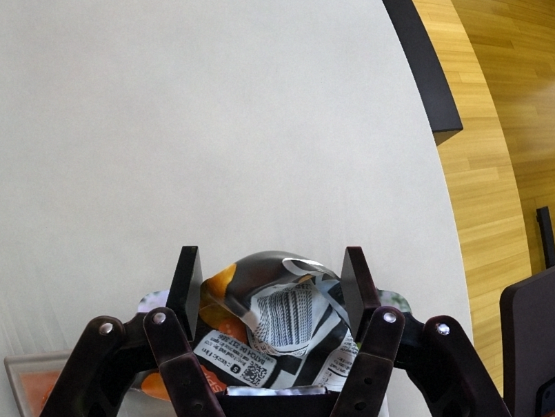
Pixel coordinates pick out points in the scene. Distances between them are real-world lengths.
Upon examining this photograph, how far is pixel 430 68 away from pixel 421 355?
1.238 ft

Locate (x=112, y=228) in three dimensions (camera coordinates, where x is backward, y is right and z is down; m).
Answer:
(-0.289, -0.145, 0.017)

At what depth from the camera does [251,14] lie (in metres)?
0.339

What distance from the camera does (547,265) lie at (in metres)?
1.289

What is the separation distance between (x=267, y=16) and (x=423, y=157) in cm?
22.0

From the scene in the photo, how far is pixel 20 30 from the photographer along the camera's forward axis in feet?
0.991

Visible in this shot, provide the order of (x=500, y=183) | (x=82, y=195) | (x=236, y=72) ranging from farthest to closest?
1. (x=500, y=183)
2. (x=236, y=72)
3. (x=82, y=195)

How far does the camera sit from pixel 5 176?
280 millimetres

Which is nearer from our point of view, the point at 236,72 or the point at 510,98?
the point at 236,72

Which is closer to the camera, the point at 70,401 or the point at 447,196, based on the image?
the point at 70,401

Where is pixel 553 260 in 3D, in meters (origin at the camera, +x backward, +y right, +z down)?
(-1.284, 1.287, 0.222)

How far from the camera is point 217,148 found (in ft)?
1.025

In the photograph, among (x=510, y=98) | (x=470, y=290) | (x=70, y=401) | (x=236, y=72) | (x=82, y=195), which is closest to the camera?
(x=70, y=401)

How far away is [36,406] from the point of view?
0.249 m

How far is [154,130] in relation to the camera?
30.7cm

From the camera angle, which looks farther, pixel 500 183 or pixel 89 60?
pixel 500 183

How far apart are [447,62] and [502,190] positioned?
24.52 inches

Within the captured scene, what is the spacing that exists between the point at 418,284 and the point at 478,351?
1.261 m

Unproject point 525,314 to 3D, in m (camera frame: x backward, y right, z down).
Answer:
(-0.347, 0.305, 0.125)

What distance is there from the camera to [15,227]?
275 mm

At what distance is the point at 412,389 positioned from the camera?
0.305 metres

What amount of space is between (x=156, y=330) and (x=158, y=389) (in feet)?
0.223

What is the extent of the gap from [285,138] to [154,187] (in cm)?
12.7
